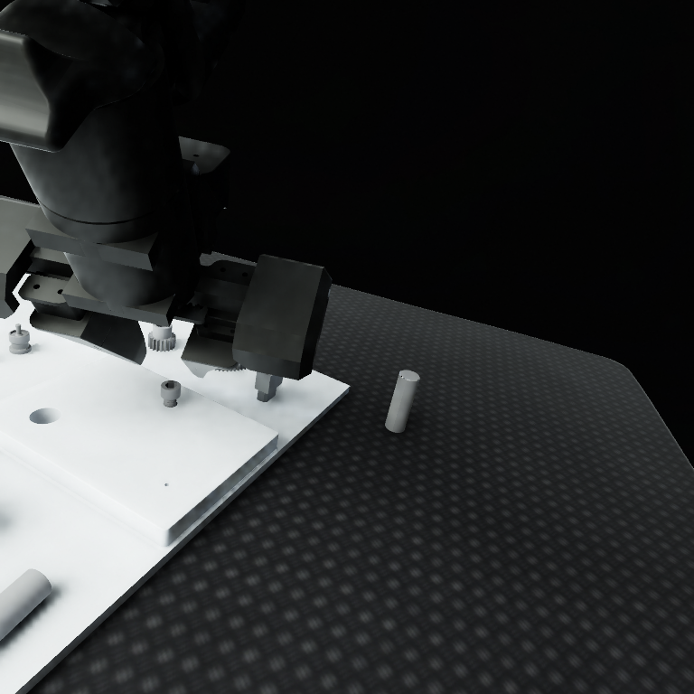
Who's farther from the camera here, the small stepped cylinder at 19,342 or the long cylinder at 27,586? The small stepped cylinder, by depth.
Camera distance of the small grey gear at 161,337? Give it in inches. Roughly 16.7 in from the viewpoint.
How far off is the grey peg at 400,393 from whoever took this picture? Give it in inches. 15.2 in.
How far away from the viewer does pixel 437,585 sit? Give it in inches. That's 11.0 in.
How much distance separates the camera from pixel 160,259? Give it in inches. 8.5 in, roughly.
